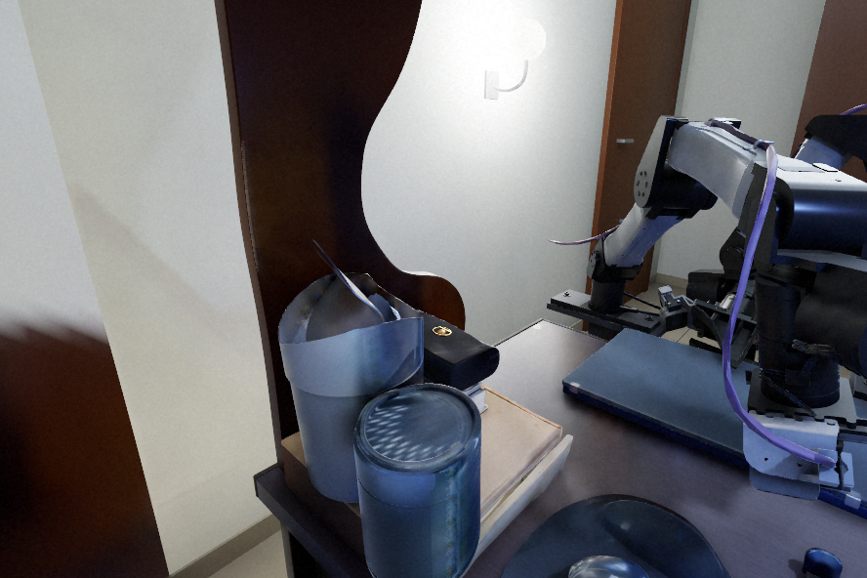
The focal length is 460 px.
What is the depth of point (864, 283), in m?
0.297
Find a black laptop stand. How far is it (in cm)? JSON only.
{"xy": [825, 576], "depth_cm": 37.9}
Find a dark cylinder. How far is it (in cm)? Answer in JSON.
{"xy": [402, 469], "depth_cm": 27.9}
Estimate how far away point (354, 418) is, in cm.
35.5
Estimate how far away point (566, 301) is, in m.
0.931
